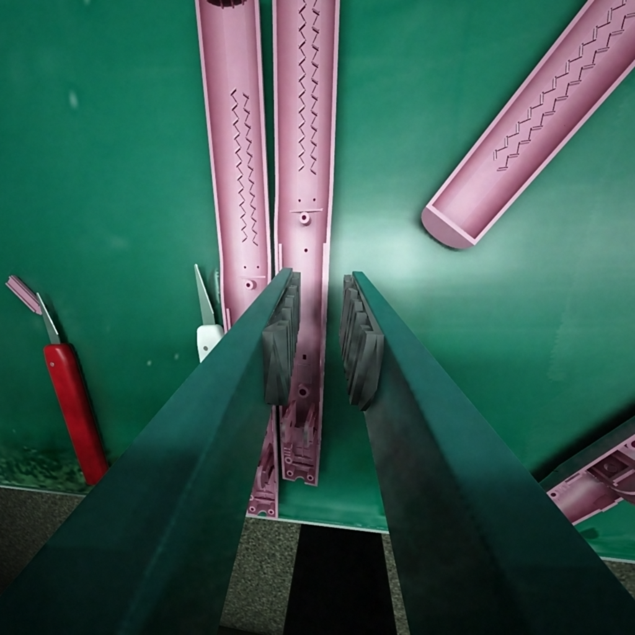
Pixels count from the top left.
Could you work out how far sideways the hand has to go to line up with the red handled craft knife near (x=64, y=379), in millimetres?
left by 184
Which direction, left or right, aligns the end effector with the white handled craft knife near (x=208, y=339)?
left
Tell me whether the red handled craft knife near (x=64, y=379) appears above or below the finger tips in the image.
Below
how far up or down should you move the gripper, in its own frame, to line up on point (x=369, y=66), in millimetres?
up by 89
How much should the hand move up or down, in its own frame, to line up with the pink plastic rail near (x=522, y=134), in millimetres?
up by 61
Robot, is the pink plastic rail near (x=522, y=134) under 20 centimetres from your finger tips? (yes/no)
Yes
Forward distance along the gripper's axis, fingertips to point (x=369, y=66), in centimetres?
6
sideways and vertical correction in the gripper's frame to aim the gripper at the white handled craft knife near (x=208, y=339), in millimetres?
left by 68, then down by 36
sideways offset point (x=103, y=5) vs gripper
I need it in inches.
left by 4
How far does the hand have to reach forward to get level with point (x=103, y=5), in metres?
0.09
